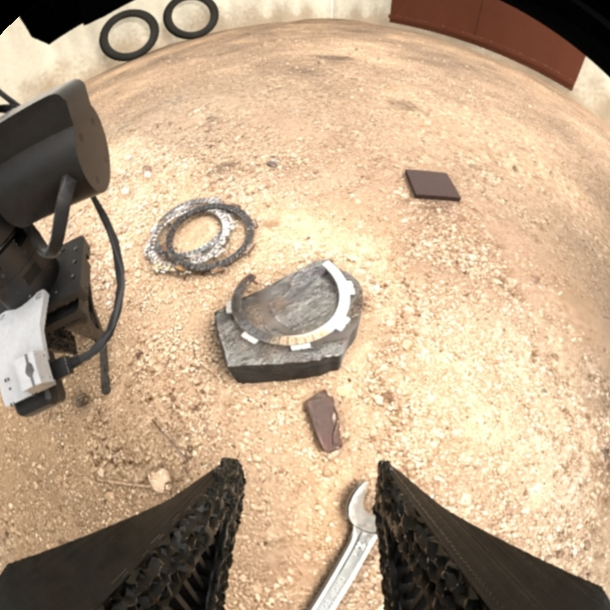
measured depth of the brown broken fragment at (316, 409) = 24.4 cm.
estimated depth of the spot at pixel (191, 568) = 4.1 cm.
the grey flat stone block at (275, 315) z distance from camera = 26.9 cm.
the brown tile at (418, 181) vs the silver open end wrench at (341, 570) farther = The brown tile.
the spot at pixel (500, 95) camera range = 87.8 cm.
estimated depth of the spot at pixel (508, 153) = 50.6 cm.
